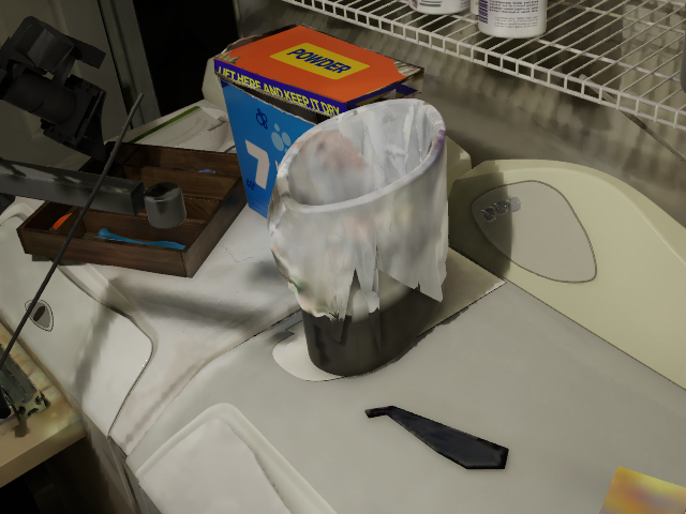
how far away is the bin seen at (344, 251) from the camera in this shot
Write numbers in words. -> One thousand forty-seven millimetres.
How far away from the viewer does the dark flat tapered slab seen at (441, 441) sit? Write numbers in words. -> One thousand sixty-nine millimetres.
Estimate how far from the lens pixel (548, 405) is. Write numbers in words. -> One thousand one hundred four millimetres.
What's the camera depth reading for pixel (428, 509)? Write numbers in words. -> Nine hundred ninety-eight millimetres.
Check whether the distance from the camera to pixel (623, 459) exceeds 600 millimetres. -> Yes.
